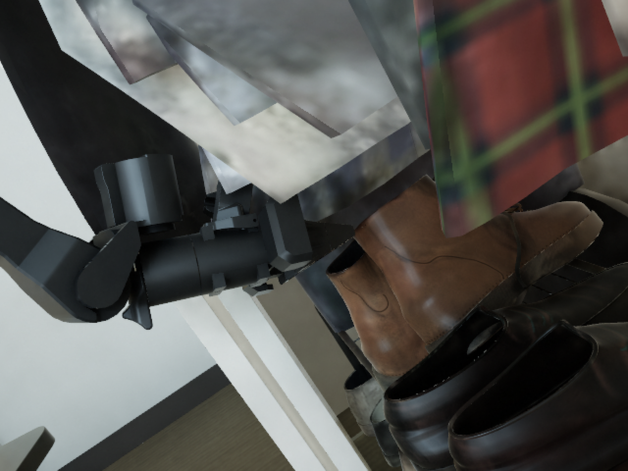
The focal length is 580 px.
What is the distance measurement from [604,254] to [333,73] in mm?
685

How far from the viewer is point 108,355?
2.086 m

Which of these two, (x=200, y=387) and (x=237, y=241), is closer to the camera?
(x=237, y=241)

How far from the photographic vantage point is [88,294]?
44.7 centimetres

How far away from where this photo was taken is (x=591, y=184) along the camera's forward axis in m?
1.033

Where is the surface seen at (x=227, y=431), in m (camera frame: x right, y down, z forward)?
(-0.285, 0.645, 1.915)

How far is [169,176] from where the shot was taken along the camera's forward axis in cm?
51.3

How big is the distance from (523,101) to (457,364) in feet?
1.323

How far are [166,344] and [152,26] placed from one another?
1.875m

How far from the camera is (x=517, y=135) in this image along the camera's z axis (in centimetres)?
20.1

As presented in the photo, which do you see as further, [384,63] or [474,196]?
[384,63]

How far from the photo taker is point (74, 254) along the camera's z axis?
451 mm

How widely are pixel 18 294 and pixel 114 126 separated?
5.313 ft

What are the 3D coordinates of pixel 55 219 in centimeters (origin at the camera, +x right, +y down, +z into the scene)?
(-86.3, -5.4, 196.5)

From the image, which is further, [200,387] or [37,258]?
[200,387]

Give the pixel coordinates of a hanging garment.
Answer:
[123, 40]

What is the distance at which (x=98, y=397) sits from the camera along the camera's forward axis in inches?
82.82

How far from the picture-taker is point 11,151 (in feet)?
6.227
